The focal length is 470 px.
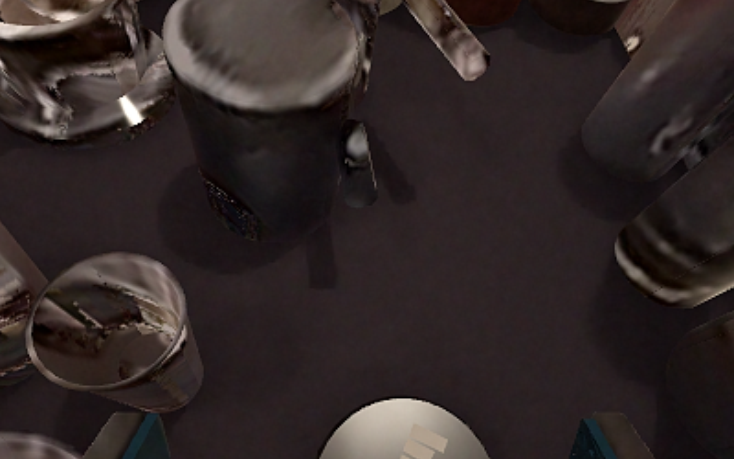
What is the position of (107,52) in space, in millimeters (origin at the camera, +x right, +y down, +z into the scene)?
(-116, -78, 220)

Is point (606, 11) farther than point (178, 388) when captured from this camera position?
Yes

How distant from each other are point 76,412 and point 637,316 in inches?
10.04

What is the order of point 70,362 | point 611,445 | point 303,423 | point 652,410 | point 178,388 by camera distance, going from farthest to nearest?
point 652,410, point 303,423, point 178,388, point 70,362, point 611,445

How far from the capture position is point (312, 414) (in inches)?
7.42

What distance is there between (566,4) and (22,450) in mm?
371

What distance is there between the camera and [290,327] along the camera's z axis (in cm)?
20.7

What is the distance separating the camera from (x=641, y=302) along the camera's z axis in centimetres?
23.8

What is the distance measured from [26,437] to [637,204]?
0.30 meters

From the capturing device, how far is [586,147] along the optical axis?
28.9 cm

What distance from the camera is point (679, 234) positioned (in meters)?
0.21

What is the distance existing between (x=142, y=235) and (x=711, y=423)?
0.26 metres

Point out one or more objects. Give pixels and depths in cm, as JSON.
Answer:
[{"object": "shiny rounded container", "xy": [17, 13], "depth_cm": 22.8}, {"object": "dark grey container", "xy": [239, 74], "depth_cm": 15.7}, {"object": "small cup", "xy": [109, 342], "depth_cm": 16.4}]

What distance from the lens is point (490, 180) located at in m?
0.27

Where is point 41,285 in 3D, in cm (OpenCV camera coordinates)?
(-12.0, 2.1, 17.4)

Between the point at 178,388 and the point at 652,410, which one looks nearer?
the point at 178,388

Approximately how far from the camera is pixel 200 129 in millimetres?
174

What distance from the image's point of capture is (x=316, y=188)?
0.669 feet
